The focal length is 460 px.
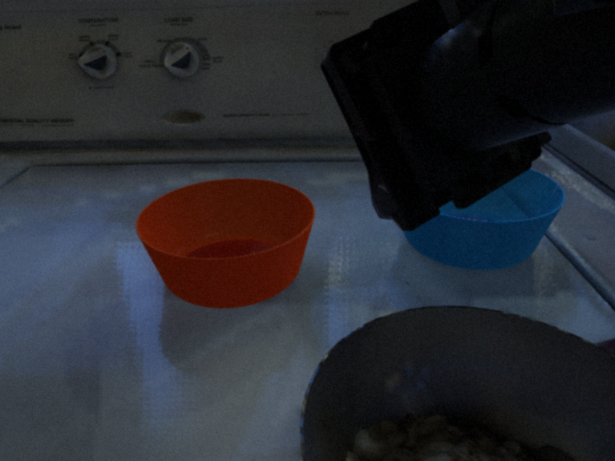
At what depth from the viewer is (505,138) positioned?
0.633 feet

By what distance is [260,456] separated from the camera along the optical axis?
0.667 feet

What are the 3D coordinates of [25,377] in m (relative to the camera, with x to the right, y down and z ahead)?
(-0.152, 0.079, 0.245)

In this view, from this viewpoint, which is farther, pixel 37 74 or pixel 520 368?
pixel 37 74

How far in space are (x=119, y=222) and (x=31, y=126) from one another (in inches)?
9.08

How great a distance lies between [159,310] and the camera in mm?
294

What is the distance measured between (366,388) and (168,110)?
0.43 meters

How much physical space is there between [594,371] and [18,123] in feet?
1.95

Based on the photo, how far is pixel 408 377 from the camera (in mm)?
199

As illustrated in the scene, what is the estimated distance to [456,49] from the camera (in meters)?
0.18

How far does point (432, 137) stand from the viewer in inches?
8.55

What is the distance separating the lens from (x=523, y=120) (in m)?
0.17

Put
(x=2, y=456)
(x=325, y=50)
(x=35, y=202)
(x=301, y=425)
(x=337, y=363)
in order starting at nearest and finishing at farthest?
(x=301, y=425)
(x=337, y=363)
(x=2, y=456)
(x=35, y=202)
(x=325, y=50)

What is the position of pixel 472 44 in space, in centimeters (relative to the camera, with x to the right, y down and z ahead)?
(6.2, -7.0, 17.2)

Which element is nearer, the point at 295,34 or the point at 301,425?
the point at 301,425

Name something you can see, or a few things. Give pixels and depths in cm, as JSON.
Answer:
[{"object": "grey bowl", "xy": [545, 365], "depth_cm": 18.6}, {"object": "orange bowl", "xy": [255, 228], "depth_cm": 37.1}, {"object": "oats", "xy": [400, 431], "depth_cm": 19.1}, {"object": "small washer knob", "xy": [98, 63], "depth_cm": 51.2}]

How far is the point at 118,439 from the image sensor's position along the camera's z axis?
211mm

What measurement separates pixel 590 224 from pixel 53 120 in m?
0.56
